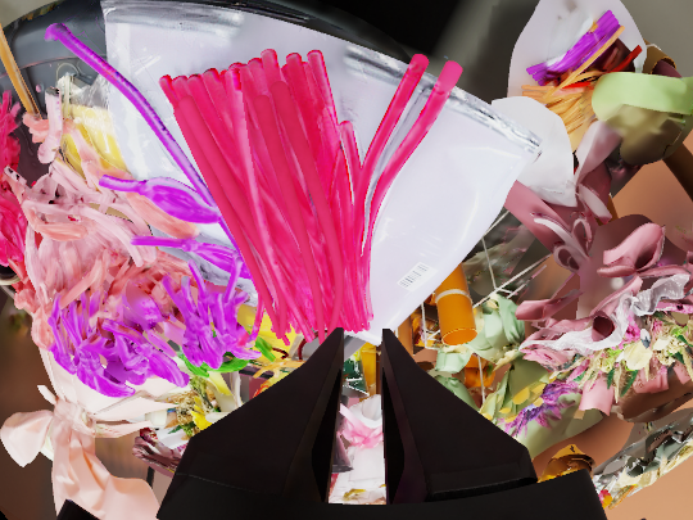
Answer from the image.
Q1. Camera view: the mauve wrapped bouquet at 633,339 left or right of the gripper? Answer in a sentence.
A1. The side of the gripper that the mauve wrapped bouquet at 633,339 is on is the right.

Q2. Camera view: the spot at pixel 336,148 left or right of the gripper? Answer in a sentence.
A2. The side of the gripper that the spot at pixel 336,148 is on is the left.

Q3. Camera view: the spot at pixel 191,220 left or right of the gripper? Answer in a sentence.
A3. The side of the gripper that the spot at pixel 191,220 is on is the left.

Q4. Camera view: the spot at pixel 245,76 left or right of the gripper? Answer in a sentence.
A4. The side of the gripper that the spot at pixel 245,76 is on is the left.

Q5. How far in front of the tool tip does the spot at pixel 191,220 sit along the approach axis, ignoring sideways offset? Answer in a sentence.
A5. Looking down the gripper's axis, the fingertips are behind the spot at pixel 191,220 by 0.106 meters.

